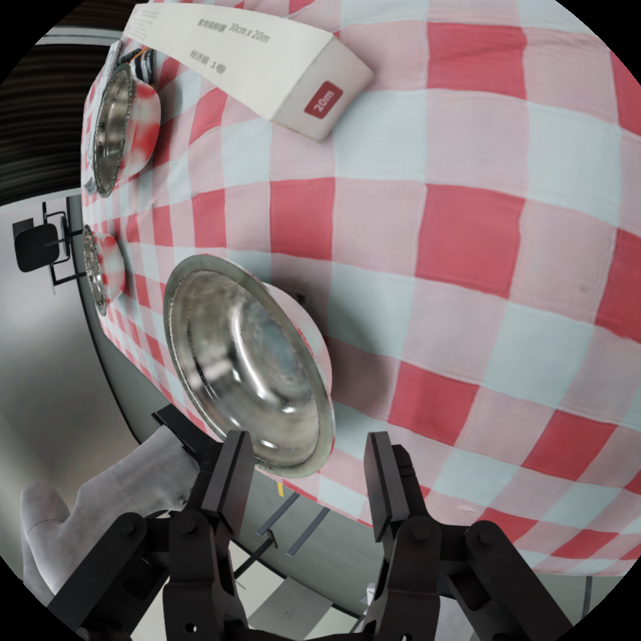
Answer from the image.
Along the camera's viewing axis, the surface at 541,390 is 0.089 meters out.
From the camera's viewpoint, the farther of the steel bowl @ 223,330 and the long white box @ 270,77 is the steel bowl.
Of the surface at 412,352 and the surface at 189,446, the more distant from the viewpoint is the surface at 189,446.
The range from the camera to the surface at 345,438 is 0.163 meters.
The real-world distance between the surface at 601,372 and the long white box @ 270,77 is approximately 0.172 meters.
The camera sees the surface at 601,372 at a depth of 0.069 meters.
